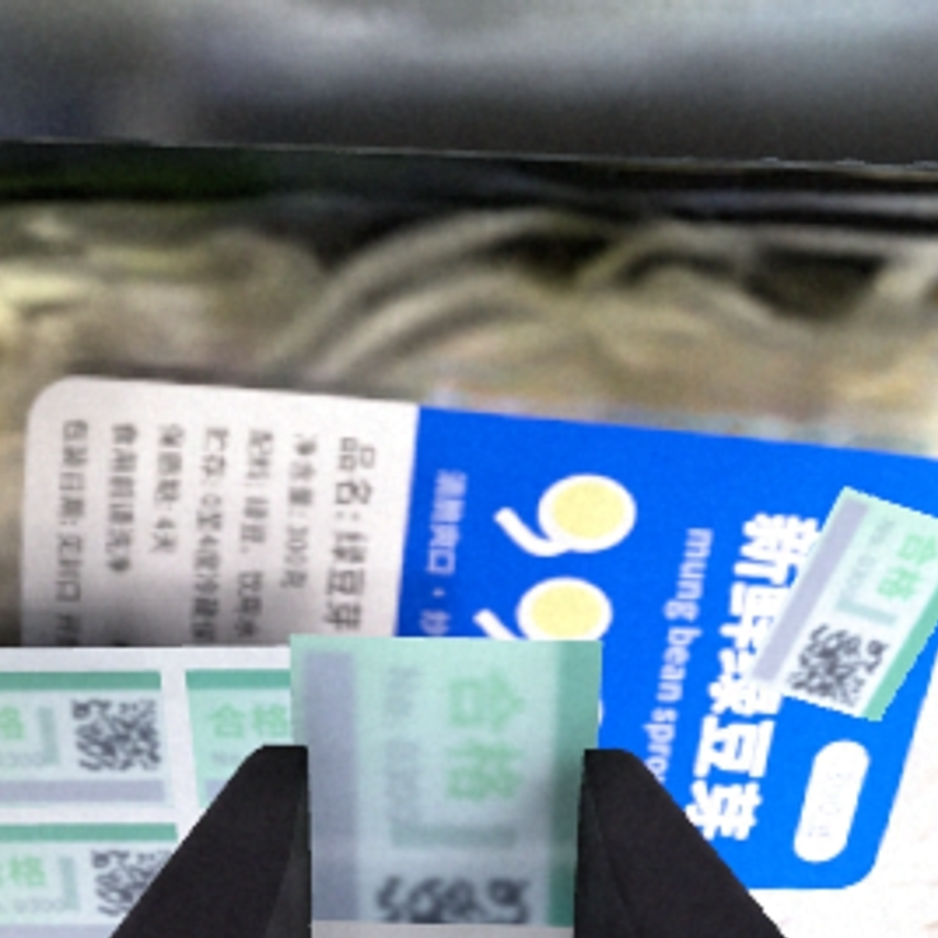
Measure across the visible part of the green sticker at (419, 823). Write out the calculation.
Physical size ≈ 1.5 cm
Edges: (312, 821), (577, 826)
Size in the image = √((577 − 312)² + (826 − 821)²) = 265 px
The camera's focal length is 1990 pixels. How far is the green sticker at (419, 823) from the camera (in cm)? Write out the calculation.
Depth = focal length × physical size / size in the image = 1990 × 1.5 / 265 = 11.3 cm
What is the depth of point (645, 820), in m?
0.101
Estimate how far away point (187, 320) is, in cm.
21.0
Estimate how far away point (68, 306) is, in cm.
20.9
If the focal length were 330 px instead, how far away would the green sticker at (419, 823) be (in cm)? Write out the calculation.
Depth = focal length × physical size / size in the image = 330 × 1.5 / 265 = 1.9 cm
